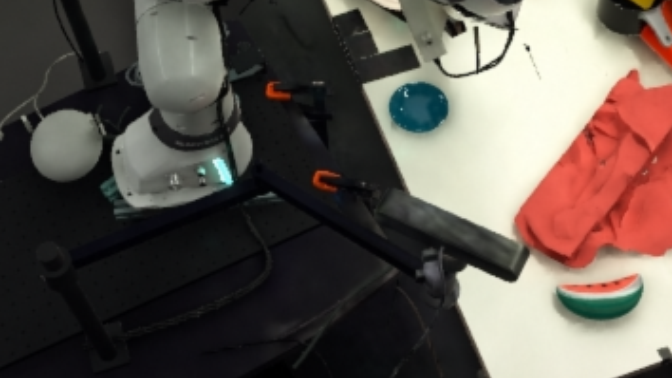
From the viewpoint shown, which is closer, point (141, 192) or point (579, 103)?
point (141, 192)

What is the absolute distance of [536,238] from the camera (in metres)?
1.75

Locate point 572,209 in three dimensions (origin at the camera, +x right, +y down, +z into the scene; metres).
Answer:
(0.361, 0.032, 1.738)

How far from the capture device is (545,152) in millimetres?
1836

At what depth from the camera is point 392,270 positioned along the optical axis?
176.1 cm

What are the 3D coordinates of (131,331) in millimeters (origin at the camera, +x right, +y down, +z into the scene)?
(-307, 214, 1707)

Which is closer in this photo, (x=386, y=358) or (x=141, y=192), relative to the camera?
(x=141, y=192)

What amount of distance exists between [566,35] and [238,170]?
2.035ft

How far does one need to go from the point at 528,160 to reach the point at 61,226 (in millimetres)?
755

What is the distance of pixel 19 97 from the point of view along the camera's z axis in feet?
9.34

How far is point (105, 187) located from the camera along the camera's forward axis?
5.915 ft

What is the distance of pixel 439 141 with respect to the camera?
1853 mm

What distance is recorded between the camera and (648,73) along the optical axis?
1.90 metres

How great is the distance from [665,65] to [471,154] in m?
0.37

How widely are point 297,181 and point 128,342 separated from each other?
1.205ft

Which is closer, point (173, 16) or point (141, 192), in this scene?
point (173, 16)

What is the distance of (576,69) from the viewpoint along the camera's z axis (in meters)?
1.91

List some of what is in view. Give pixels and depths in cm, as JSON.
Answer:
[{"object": "black pot", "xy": [621, 19], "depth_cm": 189.2}, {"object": "red shirt", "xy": [591, 209], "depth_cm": 173.7}]
